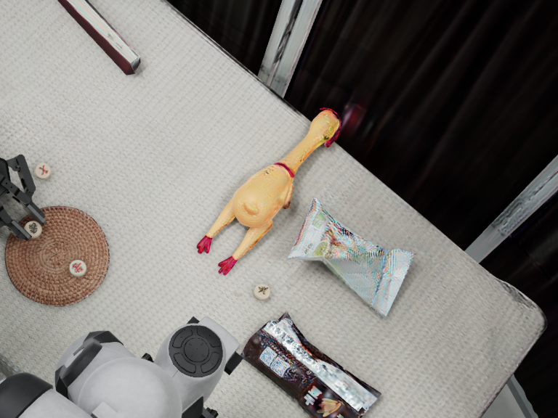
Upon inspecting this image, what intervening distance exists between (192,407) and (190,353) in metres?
0.07

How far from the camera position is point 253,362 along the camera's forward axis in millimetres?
2093

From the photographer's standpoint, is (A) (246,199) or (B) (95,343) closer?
(B) (95,343)

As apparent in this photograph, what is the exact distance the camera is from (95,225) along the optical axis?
2126 mm

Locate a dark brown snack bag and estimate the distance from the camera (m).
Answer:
[288, 349], 2.081 m

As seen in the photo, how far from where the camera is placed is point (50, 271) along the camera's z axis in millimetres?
2093

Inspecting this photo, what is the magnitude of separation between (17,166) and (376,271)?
0.57m

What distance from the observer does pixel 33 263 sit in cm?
209.3

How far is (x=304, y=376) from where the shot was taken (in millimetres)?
2079

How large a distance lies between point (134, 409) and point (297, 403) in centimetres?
72.0

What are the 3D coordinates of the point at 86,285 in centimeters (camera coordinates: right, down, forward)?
(-29.0, 11.6, 209.5)

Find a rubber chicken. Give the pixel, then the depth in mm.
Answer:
[264, 186], 2130 mm

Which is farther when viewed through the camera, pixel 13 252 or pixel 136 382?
pixel 13 252

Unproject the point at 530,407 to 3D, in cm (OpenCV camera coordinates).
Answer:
(50.4, 39.8, 278.2)

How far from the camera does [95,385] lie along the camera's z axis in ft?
4.61

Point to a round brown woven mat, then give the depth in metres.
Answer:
(36, 272), 2.089 metres

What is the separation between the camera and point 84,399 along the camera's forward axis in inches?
55.47

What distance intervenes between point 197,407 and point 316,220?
1.550 feet

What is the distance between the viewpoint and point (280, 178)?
7.052ft
